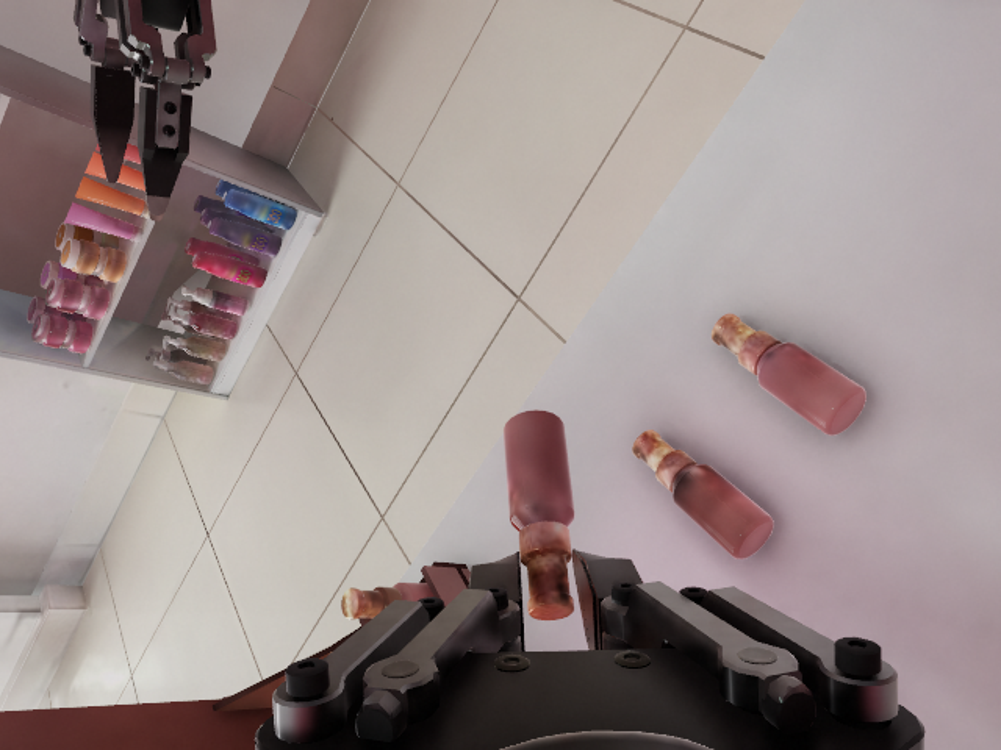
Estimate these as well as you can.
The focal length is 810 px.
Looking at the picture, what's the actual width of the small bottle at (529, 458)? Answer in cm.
1.8 cm.

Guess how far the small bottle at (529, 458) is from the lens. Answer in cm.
23.4 cm.

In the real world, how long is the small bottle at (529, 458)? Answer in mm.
60 mm.

